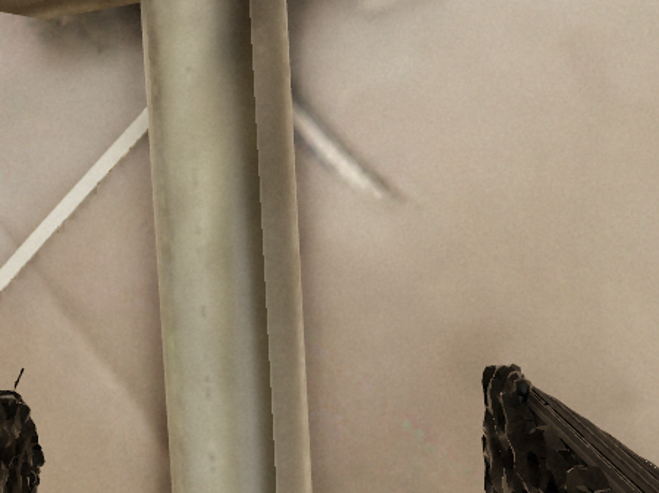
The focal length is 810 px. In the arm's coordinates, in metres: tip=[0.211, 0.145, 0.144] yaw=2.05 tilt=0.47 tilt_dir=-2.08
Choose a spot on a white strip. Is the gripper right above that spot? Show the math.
White strip: at (44, 229)
Where the gripper would land: (353, 279)
Error right in the picture ≈ -0.071 m
Error up in the picture ≈ 0.011 m
Picture right, in the arm's axes = (cos(yaw), sin(yaw)) = (cos(2.05), sin(2.05)) = (-0.461, 0.887)
Picture up, in the arm's axes = (-sin(yaw), cos(yaw)) = (-0.887, -0.461)
Move = error right · picture right + error up · picture up = -0.071 · (-0.461, 0.887) + 0.011 · (-0.887, -0.461) = (0.023, -0.068) m
Goal = tip + move = (0.211, 0.145) + (0.023, -0.068) = (0.234, 0.077) m
Distance to move = √(0.023² + (-0.068)²) = 0.072 m
Lined up (within 0.02 m)? 0.072 ≥ 0.02, so no
